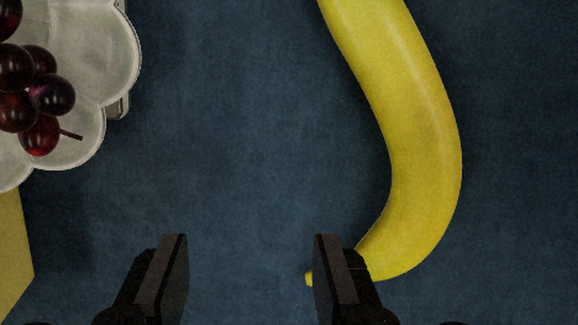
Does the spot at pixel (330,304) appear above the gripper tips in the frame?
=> no
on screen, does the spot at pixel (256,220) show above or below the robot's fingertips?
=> above
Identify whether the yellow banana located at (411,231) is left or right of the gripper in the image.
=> right
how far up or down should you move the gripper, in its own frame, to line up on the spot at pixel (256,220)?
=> down 47 mm
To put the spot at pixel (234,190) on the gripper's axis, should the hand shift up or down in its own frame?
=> down
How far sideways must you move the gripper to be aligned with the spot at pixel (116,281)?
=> left 89 mm
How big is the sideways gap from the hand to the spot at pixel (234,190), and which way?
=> left 12 mm
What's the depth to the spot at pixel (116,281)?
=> roughly 287 mm
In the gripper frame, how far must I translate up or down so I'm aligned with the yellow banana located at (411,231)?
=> down 38 mm
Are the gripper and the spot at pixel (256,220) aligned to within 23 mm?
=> no
